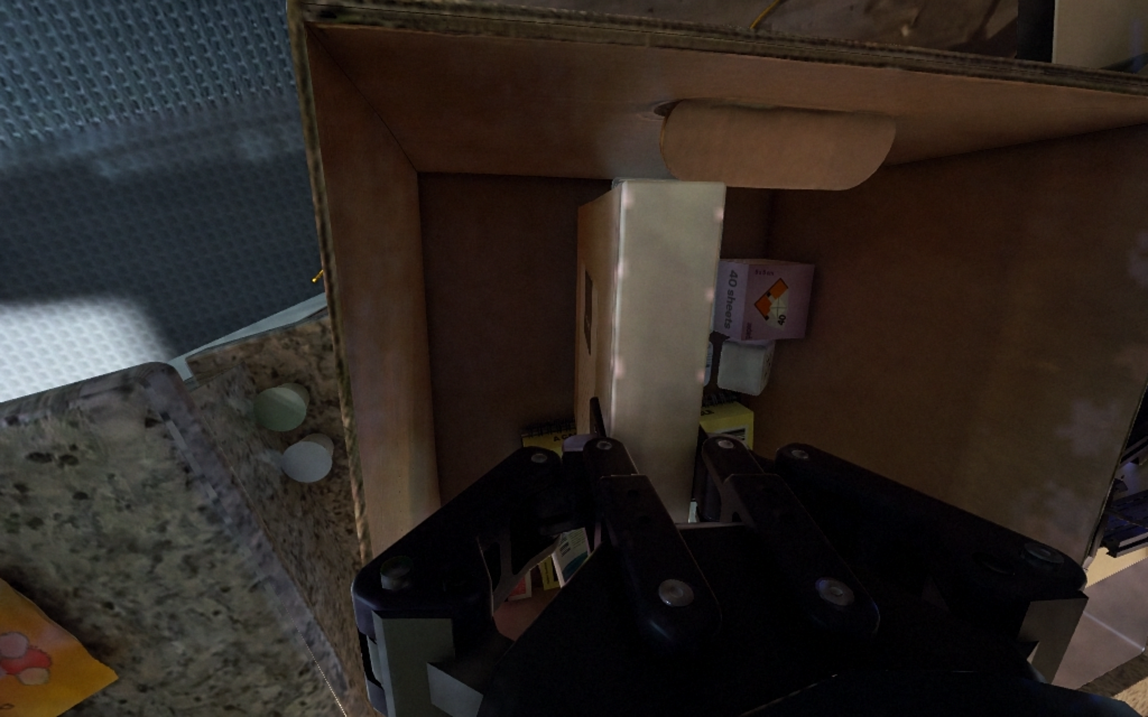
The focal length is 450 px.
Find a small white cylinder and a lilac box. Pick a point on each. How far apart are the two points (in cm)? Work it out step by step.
Small white cylinder: pixel (307, 458), depth: about 34.1 cm
Lilac box: pixel (785, 297), depth: about 35.9 cm
Gap in the image plane: about 39.2 cm
Depth gap = 35.9 - 34.1 = 1.8 cm
Total distance = sqrt(gap in the image plane^2 + depth gap^2) = sqrt(39.2^2 + 1.8^2) = 39.2 cm
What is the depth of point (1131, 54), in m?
0.34
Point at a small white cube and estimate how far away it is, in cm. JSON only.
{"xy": [742, 370], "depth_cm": 38.5}
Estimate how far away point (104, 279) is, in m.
0.99
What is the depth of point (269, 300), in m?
1.08
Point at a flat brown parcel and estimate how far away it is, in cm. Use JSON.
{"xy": [629, 233], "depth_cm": 11.2}
